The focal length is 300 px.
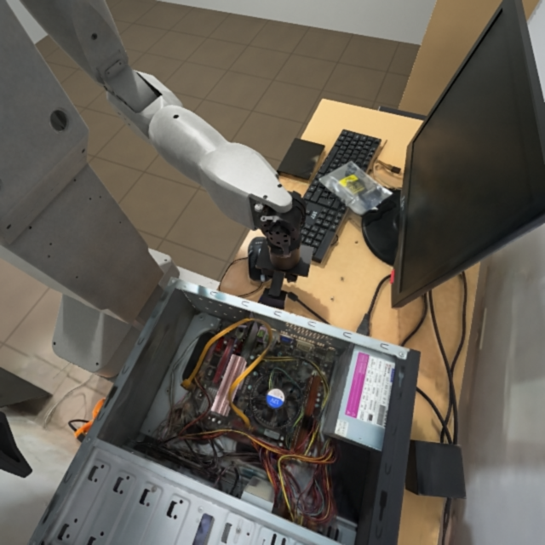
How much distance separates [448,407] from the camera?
21.90 inches

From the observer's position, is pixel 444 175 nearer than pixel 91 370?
Yes

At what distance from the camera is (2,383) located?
1246 millimetres

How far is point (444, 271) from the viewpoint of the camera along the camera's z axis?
17.14 inches

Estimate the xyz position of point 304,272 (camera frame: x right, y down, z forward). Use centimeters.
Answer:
(6.0, 0.1, 56.9)

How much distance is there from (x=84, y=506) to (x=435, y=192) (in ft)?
2.338

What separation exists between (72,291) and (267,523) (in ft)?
1.654

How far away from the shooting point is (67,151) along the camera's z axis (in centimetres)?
40.5

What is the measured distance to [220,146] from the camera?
19.99 inches

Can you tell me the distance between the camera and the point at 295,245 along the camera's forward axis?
0.521 m

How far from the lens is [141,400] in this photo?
0.530 metres

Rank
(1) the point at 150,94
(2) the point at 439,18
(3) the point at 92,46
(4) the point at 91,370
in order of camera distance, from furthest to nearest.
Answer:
1. (2) the point at 439,18
2. (4) the point at 91,370
3. (1) the point at 150,94
4. (3) the point at 92,46

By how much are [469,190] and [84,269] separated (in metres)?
0.669

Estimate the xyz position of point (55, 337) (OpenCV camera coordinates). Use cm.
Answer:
(-73.5, 22.1, 102.6)

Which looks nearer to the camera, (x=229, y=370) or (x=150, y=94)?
(x=229, y=370)

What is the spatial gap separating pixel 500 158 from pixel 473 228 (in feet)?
0.308

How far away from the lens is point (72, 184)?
494 millimetres
